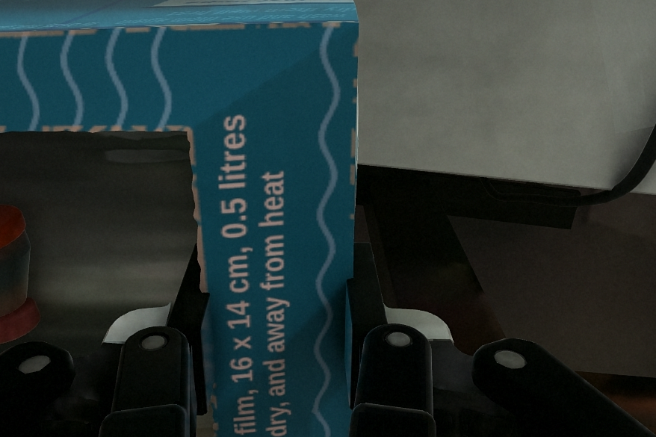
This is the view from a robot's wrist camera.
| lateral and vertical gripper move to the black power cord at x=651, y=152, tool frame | 7.6 inches right; 1.5 inches down |
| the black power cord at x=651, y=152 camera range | 13.8 inches |
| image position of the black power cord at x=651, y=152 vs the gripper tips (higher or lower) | higher |
